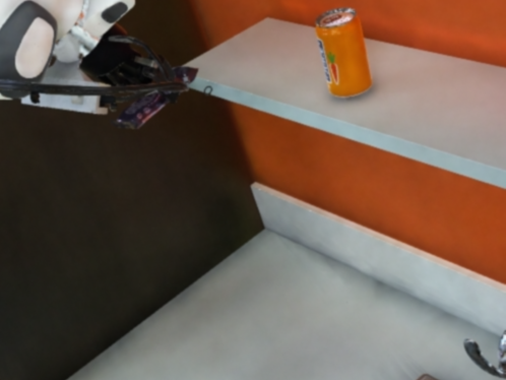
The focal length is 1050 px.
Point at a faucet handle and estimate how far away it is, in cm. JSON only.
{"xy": [487, 366], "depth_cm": 147.8}
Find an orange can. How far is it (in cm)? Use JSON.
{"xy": [335, 32], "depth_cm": 129.9}
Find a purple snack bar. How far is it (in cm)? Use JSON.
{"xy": [126, 121], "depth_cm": 137.8}
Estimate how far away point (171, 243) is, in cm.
192.9
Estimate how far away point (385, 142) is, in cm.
124.9
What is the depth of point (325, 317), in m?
1.783
